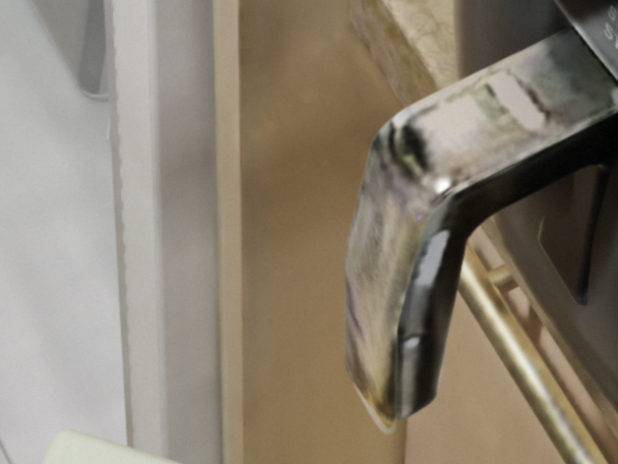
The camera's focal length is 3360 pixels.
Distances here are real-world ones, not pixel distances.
- point-to-point distance the spot at pixel x=415, y=455–the spot at pixel x=445, y=185: 0.6 m.
- closer to viewer the spot at pixel x=143, y=123 vs the spot at pixel x=177, y=459: The spot at pixel x=143, y=123.
- line length the spot at pixel x=198, y=283 to the spot at pixel x=143, y=123: 0.1 m.
- distance from camera to the spot at pixel x=415, y=455: 1.4 m.
- the spot at pixel x=191, y=366 depth from viewpoint: 1.4 m.
- the spot at pixel x=158, y=346 to the spot at pixel x=177, y=459 straight line: 0.1 m.
- camera-to-spot at pixel x=445, y=185 distance: 0.9 m.
